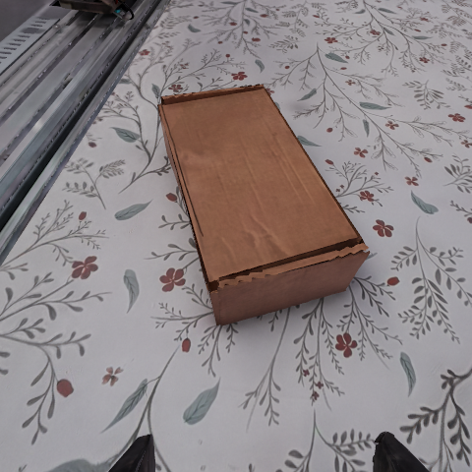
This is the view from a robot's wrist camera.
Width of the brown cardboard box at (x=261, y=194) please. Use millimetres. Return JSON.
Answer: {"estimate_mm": 93}
